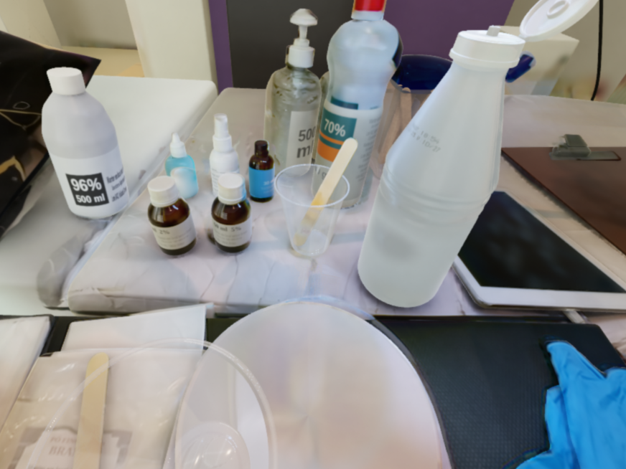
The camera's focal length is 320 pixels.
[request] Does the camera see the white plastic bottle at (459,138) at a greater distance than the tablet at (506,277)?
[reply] nope
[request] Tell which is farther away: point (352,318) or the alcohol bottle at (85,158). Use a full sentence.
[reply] From the camera's viewpoint, the farther of point (352,318) and the alcohol bottle at (85,158) is the alcohol bottle at (85,158).
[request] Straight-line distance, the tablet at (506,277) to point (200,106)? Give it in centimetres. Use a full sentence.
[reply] The straight-line distance between the tablet at (506,277) and point (200,106) is 64.1 cm.
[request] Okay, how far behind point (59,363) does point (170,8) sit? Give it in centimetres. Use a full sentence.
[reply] The range offset of point (170,8) beyond point (59,363) is 130.2 cm.
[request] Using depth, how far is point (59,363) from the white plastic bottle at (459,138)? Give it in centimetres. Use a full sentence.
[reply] The estimated distance from the white plastic bottle at (459,138) to point (59,363) is 30.9 cm.
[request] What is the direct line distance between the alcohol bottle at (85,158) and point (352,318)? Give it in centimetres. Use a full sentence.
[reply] The segment joining the alcohol bottle at (85,158) and point (352,318) has a length of 32.1 cm.
